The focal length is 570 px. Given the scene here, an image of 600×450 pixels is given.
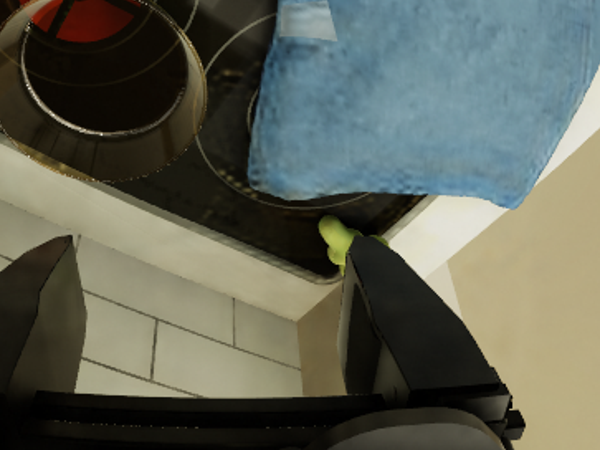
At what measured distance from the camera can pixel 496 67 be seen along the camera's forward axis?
221mm

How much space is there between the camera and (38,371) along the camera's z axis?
8.1 cm

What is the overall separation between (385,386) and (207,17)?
0.166m

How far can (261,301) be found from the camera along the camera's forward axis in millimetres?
338

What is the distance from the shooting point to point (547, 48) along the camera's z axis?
0.712ft

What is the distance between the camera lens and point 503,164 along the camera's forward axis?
26.3 cm

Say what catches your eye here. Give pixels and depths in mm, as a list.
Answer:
- pan (66, 108): 222 mm

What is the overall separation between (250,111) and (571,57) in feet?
0.471

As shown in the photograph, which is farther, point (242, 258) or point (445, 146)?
point (242, 258)

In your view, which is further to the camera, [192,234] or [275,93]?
[192,234]

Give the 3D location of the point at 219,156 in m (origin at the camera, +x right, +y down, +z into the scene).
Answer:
(-0.036, -0.031, 0.253)

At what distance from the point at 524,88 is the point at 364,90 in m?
0.073

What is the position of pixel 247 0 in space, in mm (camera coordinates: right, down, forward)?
(-19, -84, 201)

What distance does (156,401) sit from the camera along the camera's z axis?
0.081 meters

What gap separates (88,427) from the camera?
2.93 inches

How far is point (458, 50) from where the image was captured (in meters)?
0.213

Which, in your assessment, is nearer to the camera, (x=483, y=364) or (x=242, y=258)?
(x=483, y=364)

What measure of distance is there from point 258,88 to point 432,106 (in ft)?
0.241
